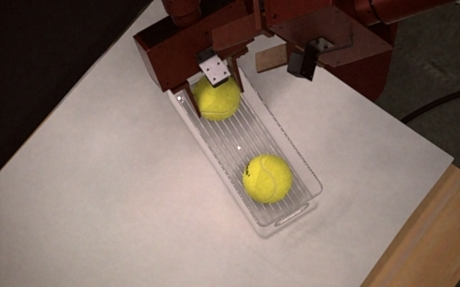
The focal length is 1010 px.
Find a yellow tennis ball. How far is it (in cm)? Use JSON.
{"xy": [262, 176], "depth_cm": 132.9}
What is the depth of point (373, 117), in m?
1.43
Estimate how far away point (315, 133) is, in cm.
142.3
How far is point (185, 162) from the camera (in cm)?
140.9
